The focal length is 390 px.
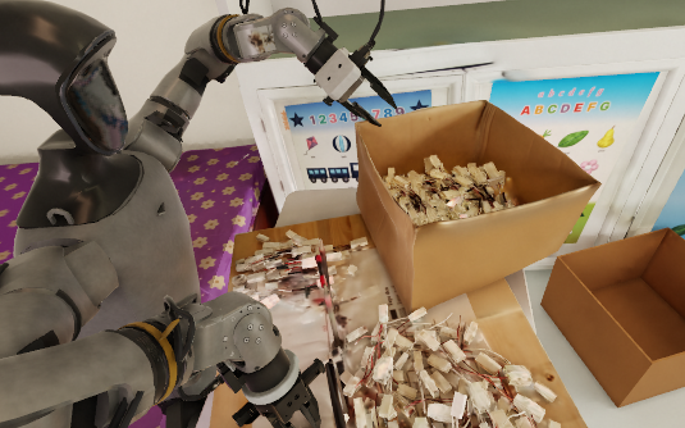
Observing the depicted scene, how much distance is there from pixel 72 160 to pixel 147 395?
0.28 m

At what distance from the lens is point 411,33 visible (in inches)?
47.05

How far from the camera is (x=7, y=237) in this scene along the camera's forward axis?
1.42 meters

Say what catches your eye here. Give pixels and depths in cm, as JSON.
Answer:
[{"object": "thin dark rod", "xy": [337, 405], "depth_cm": 36.3}]

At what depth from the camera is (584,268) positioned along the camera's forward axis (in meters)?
1.42

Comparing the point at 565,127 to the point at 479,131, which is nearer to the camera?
the point at 479,131

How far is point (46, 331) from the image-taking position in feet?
0.95

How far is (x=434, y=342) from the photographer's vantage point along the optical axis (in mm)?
512

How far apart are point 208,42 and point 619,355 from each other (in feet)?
4.42

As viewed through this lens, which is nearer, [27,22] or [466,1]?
[27,22]

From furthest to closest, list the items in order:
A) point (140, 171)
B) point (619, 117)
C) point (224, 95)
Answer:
1. point (224, 95)
2. point (619, 117)
3. point (140, 171)

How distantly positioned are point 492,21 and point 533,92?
0.901 feet

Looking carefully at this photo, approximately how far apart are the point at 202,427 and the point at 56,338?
0.28 metres

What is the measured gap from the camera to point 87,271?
0.39 metres

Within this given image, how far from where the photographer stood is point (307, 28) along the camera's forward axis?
20.14 inches

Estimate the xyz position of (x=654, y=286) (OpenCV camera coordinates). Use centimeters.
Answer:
(120.5, 27.9, 149.2)

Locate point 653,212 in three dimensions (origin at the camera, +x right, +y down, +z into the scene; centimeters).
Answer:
(110.9, -0.7, 137.6)

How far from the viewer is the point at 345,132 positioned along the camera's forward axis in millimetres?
1258
